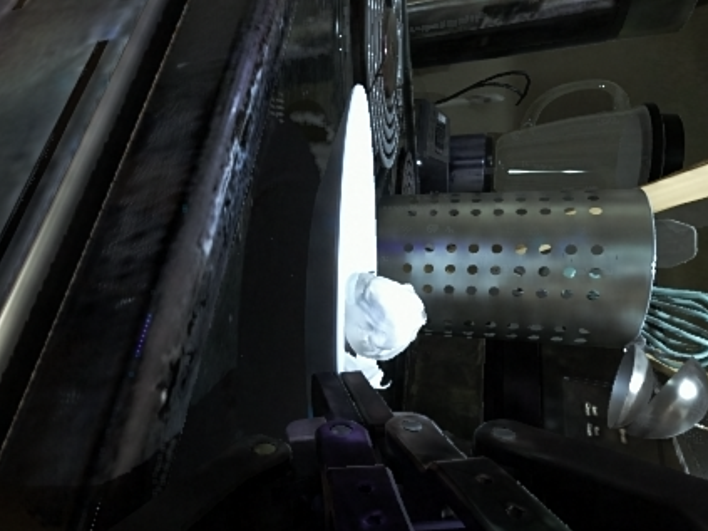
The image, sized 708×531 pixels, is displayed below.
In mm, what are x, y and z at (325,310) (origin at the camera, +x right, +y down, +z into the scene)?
(-13, 16, 178)

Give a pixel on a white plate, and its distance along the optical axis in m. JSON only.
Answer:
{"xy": [352, 235], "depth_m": 0.339}

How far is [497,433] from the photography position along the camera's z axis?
0.415 feet

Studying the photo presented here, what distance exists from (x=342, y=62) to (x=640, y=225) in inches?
8.88

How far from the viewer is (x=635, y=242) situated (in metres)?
0.409

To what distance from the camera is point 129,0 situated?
202mm

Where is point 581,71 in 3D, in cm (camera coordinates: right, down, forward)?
(37.6, -34.4, 115.0)

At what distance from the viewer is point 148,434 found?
0.362 feet

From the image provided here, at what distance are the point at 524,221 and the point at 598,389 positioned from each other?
34.1cm

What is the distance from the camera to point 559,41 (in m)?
0.675

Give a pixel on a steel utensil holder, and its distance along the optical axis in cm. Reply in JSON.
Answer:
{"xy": [496, 305], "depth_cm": 42.6}

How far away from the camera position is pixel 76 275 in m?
0.131

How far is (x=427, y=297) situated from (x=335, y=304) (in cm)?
26.9

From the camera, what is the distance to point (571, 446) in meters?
0.123

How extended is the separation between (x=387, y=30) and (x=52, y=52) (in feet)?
0.909

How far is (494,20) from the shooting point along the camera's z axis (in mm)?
646
